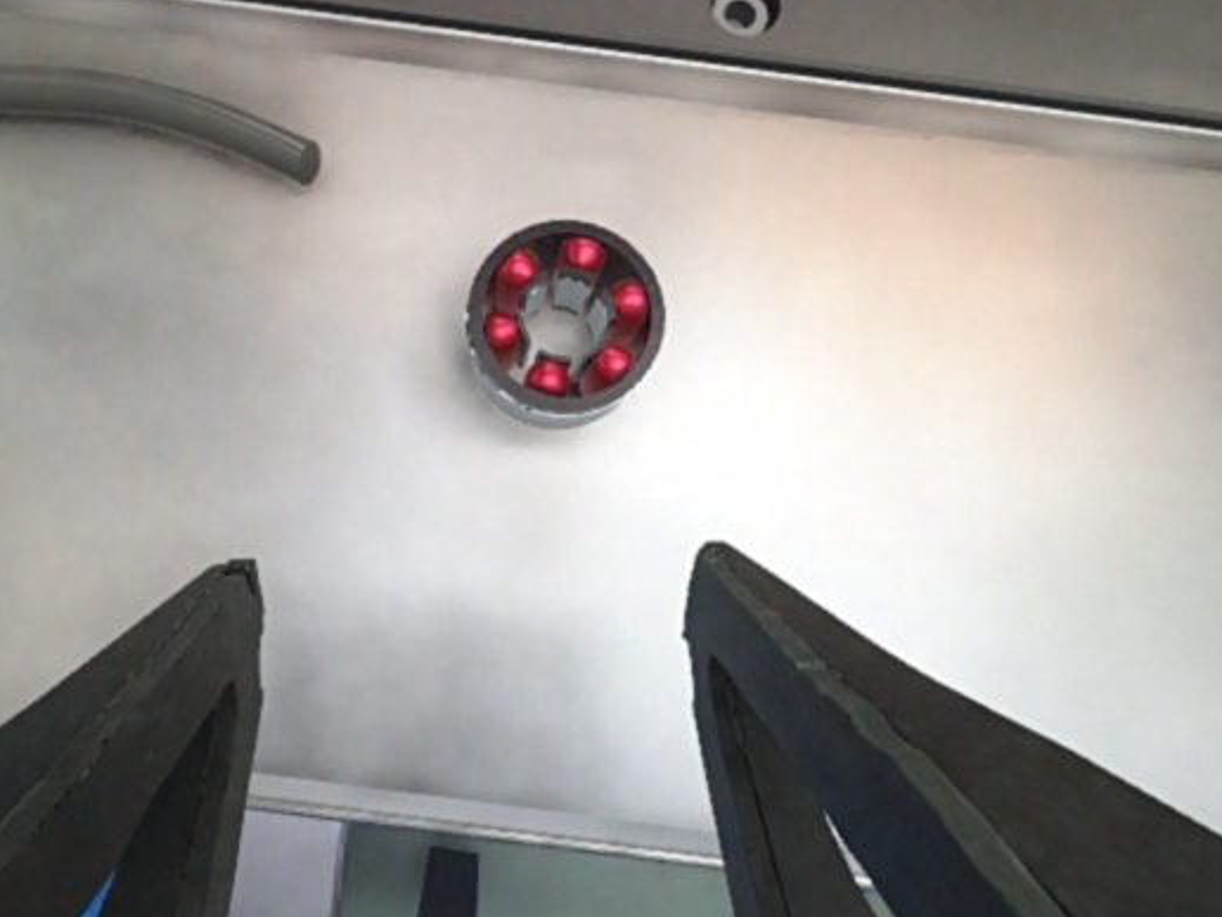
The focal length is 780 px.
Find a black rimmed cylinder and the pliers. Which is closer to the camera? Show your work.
Black rimmed cylinder: pixel (536, 401), depth ≈ 13.3 cm
Pliers: pixel (166, 105), depth ≈ 15.4 cm
Compare the depths: 13.3 < 15.4
Answer: black rimmed cylinder
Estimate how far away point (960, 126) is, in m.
0.167
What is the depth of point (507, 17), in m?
0.156
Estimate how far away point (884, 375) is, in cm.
16.1
